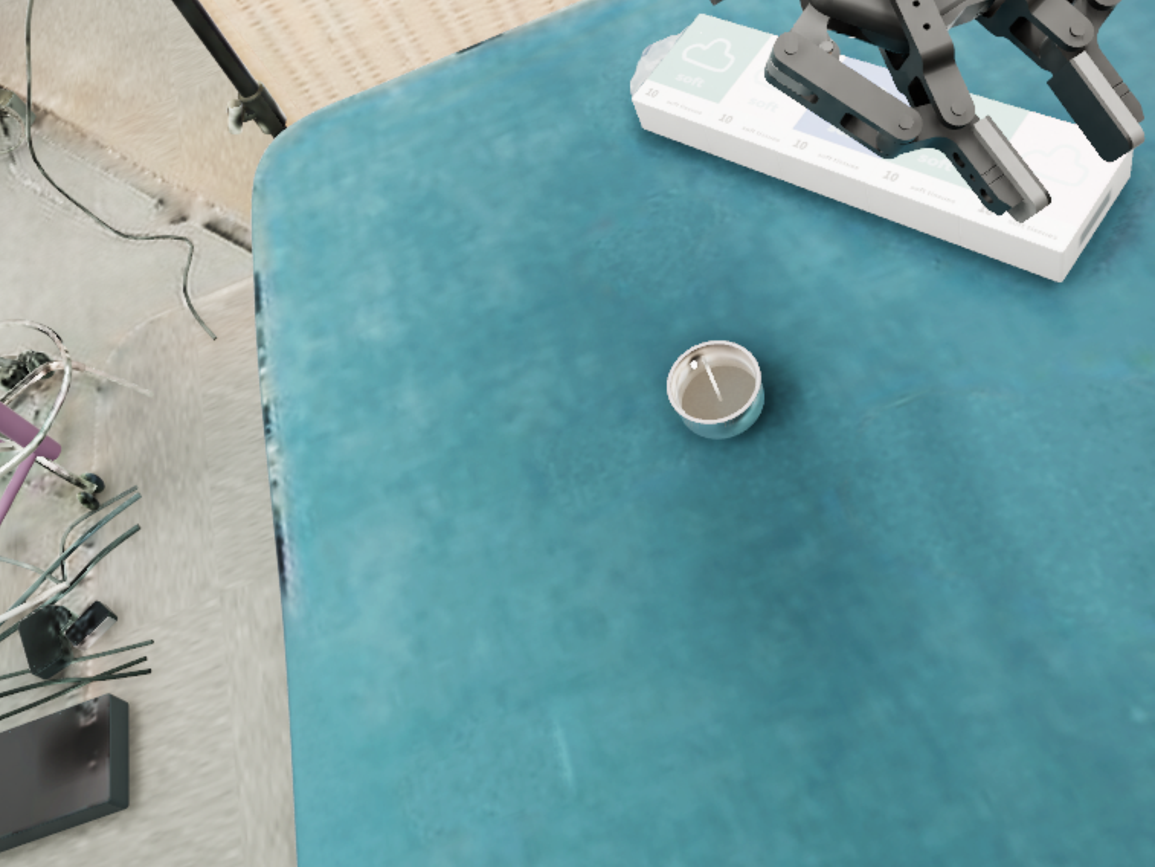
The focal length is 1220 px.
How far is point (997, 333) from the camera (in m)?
0.640
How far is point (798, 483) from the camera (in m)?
0.631
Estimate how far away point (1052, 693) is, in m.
0.541
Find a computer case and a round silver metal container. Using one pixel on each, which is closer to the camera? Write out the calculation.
Computer case: pixel (54, 780), depth ≈ 147.6 cm
Round silver metal container: pixel (710, 393), depth ≈ 66.8 cm
Compare the depths: 66.8 < 147.6
Closer to the camera: round silver metal container
